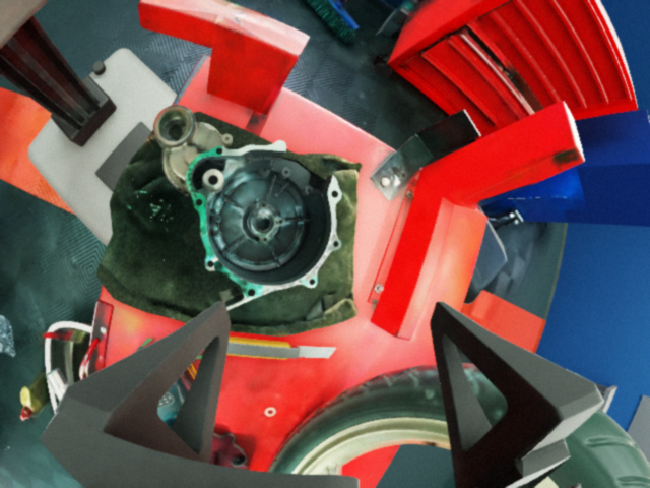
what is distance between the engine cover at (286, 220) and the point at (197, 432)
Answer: 29.6 cm
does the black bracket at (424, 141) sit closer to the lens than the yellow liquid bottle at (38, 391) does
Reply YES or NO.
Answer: YES
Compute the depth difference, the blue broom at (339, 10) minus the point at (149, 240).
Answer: 64.5 cm
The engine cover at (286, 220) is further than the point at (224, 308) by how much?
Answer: 24.7 cm
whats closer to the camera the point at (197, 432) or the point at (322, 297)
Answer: the point at (197, 432)
